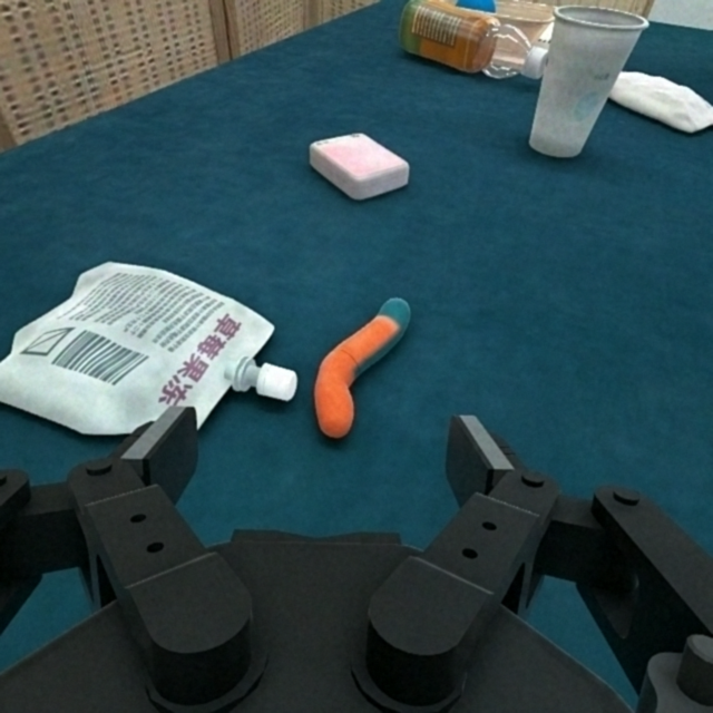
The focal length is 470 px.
[request] which is deeper the clear bottle located at <496, 49> or the white container located at <598, 35>
[reply] The clear bottle.
[request] How far into the scene is the surface at <553, 332>, counting from the camera? No need to be exact. Write numbers in words.
[reply] Twenty-eight centimetres.
[request] For the surface at <420, 13> and the surface at <118, 227>, whose distance to the camera is larger?
[reply] The surface at <420, 13>.
[request] Do you think the surface at <660, 113> or the surface at <549, 417> is closer to the camera?
[reply] The surface at <549, 417>.
[request] I want to know how far the surface at <223, 254> is from the camera. No need to be exact. Write numbers in words.
[reply] Thirty-two centimetres.
[request] How far into the scene is the surface at <194, 266>, counting from the camera? No need to be exact. Write numbers in words.
[reply] Thirty-one centimetres.
[request] Let me check the distance from the clear bottle located at <496, 49> to the white container located at <598, 35>. No need to be exact. Write numbers in words.
[reply] Twenty-three centimetres.
